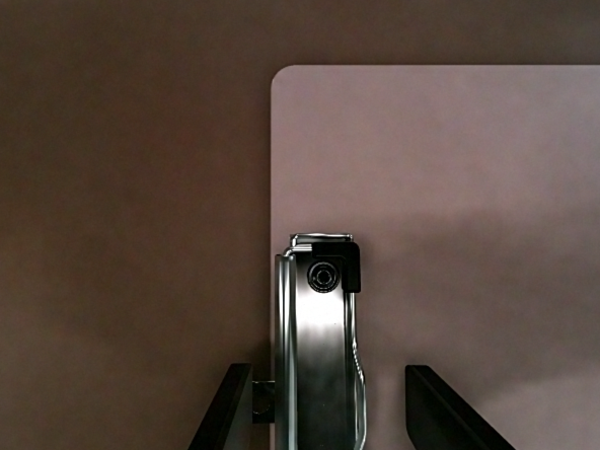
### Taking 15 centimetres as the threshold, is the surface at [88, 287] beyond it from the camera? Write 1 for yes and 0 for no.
0

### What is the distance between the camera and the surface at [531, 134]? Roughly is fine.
Roughly 7 centimetres from the viewpoint.

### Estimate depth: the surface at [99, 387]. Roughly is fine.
7 centimetres, roughly.

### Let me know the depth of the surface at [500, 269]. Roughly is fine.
Approximately 7 centimetres.

